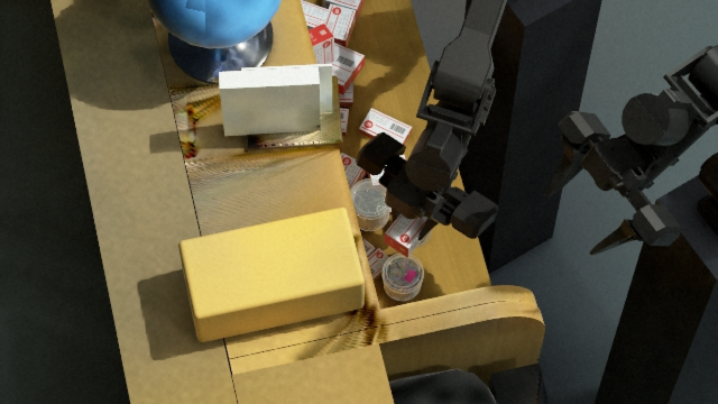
how far away is the yellow rectangular block at (248, 271) from the white rectangular block at (295, 102)
[cm] Just the number. -> 22
what is distance of the yellow rectangular block at (248, 271) to the camera
[cm] Just the number. -> 244
How far is the point at (406, 111) located from the point at (375, 155)? [cm] Just the number. -> 26
Tell me the distance from the viewpoint to the white rectangular block at (295, 102). [cm] Just the number. -> 252
